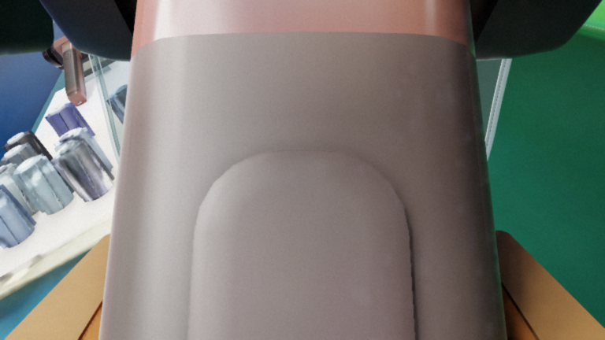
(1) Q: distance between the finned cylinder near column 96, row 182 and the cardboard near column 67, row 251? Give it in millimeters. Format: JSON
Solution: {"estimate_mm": 100}
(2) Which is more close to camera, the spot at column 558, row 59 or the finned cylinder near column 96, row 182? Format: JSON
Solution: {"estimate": "spot at column 558, row 59"}
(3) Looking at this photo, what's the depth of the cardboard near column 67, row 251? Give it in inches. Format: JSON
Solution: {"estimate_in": 25.3}
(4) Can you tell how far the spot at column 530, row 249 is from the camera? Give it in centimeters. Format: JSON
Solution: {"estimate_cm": 37.4}
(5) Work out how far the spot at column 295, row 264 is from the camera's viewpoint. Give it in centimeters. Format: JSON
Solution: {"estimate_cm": 3.8}
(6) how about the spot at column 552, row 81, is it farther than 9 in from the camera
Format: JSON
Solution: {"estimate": true}
